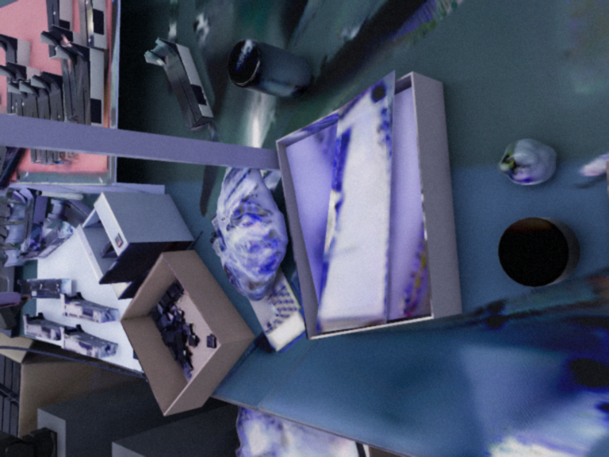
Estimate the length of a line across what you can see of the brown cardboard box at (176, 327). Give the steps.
Real span ≈ 23.2 cm
Opposite edges: (143, 281), (217, 386)
Span in pixels = √((217 − 143)² + (386 − 281)²) = 128 px
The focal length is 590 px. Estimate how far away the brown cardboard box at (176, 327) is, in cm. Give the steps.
Depth = focal length × real span ÷ span in pixels = 590 × 23.2 ÷ 128 = 106.9 cm
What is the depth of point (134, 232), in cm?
100.5
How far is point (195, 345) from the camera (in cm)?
107.7
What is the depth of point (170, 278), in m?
1.11
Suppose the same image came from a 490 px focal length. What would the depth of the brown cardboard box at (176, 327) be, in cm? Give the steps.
Depth = focal length × real span ÷ span in pixels = 490 × 23.2 ÷ 128 = 88.8 cm
